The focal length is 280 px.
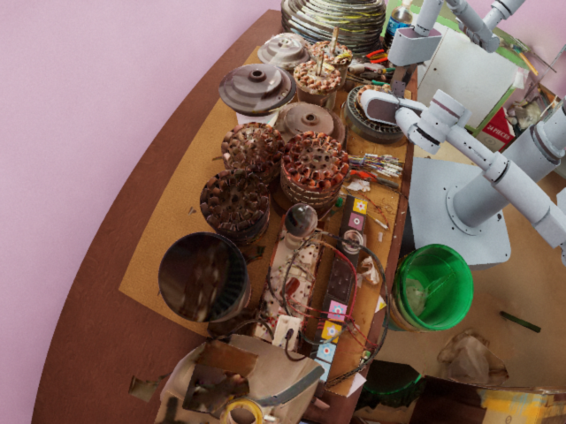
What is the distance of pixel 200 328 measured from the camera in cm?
47.4

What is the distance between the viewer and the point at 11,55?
0.674 feet

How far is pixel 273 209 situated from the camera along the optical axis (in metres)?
0.58

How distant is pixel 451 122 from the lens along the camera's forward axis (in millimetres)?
337

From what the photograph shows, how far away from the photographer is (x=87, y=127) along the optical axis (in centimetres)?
42.3

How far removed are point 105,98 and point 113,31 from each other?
0.14 m

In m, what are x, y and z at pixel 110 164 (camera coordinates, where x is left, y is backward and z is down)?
(0.384, -0.526, -0.105)

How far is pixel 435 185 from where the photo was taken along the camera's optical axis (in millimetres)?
1081

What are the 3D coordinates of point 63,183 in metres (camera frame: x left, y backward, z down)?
(0.414, -0.405, -0.054)

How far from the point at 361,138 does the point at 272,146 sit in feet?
0.93

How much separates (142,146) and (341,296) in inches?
22.68

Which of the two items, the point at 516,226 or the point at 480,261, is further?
the point at 516,226

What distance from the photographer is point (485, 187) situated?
82.5 centimetres

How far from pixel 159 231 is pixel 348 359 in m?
0.46

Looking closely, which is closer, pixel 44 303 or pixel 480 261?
pixel 44 303

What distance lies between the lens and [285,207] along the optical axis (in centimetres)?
52.0

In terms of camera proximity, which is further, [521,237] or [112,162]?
[521,237]
